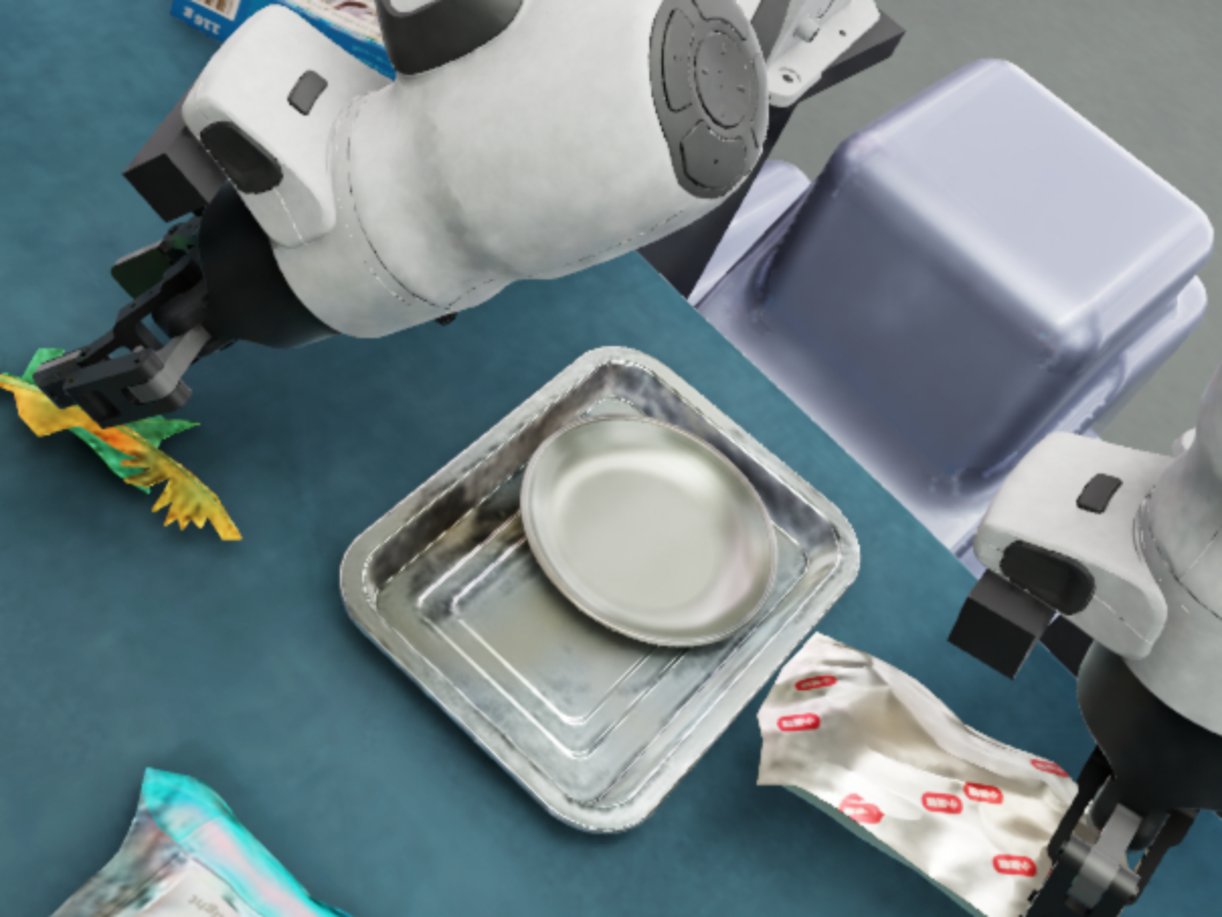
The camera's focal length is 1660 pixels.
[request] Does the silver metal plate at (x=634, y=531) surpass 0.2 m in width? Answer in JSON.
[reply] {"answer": false}
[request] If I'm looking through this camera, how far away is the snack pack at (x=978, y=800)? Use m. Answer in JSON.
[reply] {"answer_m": 0.676}
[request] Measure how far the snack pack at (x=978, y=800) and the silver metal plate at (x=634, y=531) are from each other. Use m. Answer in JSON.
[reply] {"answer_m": 0.223}
